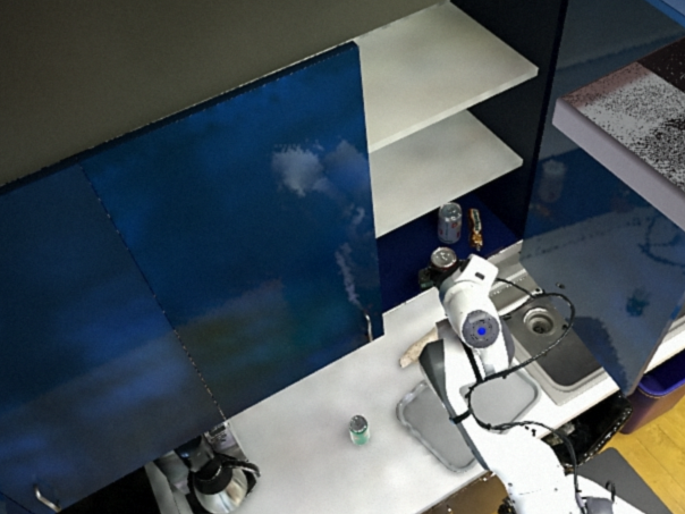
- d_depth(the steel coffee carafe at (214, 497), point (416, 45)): 1.6 feet.
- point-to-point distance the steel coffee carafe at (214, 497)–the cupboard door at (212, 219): 3.6 feet.
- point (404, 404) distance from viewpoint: 6.9 feet.
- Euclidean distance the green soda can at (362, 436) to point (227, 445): 1.3 feet.
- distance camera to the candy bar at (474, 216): 5.6 feet.
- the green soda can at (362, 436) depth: 6.5 feet.
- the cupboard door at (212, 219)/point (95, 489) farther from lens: Point (95, 489).
